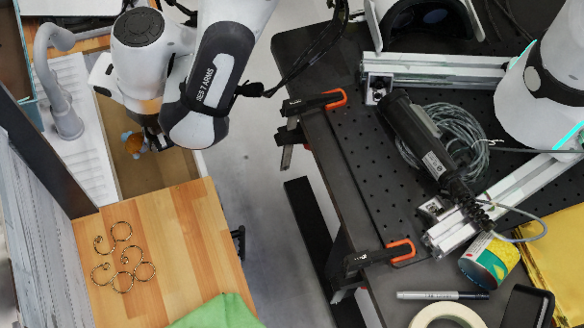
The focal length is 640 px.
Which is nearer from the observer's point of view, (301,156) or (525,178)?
(525,178)

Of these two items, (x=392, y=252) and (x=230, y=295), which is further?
(x=230, y=295)

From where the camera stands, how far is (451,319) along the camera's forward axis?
893 mm

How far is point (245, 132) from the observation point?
1.823 meters

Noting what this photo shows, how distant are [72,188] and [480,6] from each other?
0.760 metres

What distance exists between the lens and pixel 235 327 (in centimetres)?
101.4

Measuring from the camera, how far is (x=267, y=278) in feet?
5.399

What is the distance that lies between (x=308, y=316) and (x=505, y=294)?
30.29 inches

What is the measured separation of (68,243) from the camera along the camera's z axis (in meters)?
1.005

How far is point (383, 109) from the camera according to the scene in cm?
98.3

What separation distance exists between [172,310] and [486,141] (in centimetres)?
56.2

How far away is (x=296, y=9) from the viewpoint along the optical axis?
2.020 metres

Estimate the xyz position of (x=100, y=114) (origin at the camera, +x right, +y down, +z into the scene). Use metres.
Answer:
(-0.383, -0.098, 1.282)

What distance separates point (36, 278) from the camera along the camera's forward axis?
0.745 meters

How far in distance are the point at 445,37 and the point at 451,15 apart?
1.47 inches

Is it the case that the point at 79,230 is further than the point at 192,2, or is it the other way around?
the point at 192,2

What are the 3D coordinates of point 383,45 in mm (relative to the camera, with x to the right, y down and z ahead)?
(145, -188, 1013)
